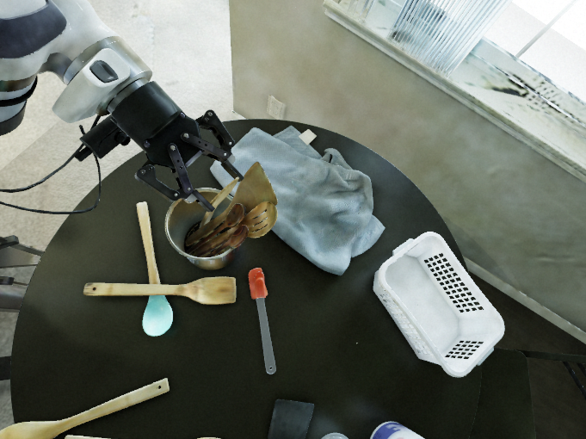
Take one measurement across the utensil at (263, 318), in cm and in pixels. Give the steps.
Actual size ≈ 23.2 cm
Edges: (254, 268), (274, 371)
Size in pixels = √((274 − 254)² + (371 − 268)²) = 105 px
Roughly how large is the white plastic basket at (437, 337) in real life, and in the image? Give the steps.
Actual size ≈ 30.8 cm
Edges: (394, 249), (480, 364)
Size in pixels = √((480 − 394)² + (364 − 249)²) = 144 px
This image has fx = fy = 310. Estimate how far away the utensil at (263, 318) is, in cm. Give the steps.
Depth = focal length × actual size / size in pixels = 310 × 23.2 / 105 = 68.5 cm
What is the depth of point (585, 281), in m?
1.34
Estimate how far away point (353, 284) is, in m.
0.77
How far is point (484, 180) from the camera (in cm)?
115.7
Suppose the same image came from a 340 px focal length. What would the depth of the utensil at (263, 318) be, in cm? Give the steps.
Depth = focal length × actual size / size in pixels = 340 × 23.2 / 105 = 75.1 cm
